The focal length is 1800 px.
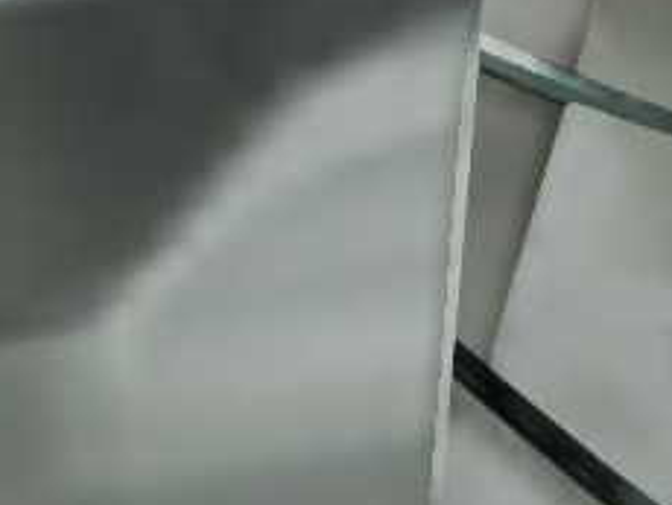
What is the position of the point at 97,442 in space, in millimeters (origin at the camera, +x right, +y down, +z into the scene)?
(-24, 19, 183)

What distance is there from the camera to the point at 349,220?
0.566 ft

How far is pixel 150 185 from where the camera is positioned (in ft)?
0.538

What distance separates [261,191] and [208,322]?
1.6cm

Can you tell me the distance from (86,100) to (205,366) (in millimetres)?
35

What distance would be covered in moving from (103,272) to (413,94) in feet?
0.110

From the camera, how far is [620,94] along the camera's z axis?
0.274 meters

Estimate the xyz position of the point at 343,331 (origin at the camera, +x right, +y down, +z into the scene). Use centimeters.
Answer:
(0.1, 0.8, 18.1)

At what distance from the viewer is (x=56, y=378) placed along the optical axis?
0.176 m

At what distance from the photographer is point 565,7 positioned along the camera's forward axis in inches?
12.31

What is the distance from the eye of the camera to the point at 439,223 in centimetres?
17.6

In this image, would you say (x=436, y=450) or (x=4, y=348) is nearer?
(x=4, y=348)

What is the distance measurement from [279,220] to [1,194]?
1.04 inches

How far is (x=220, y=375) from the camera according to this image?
0.594 feet

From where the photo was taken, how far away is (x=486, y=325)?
247 millimetres

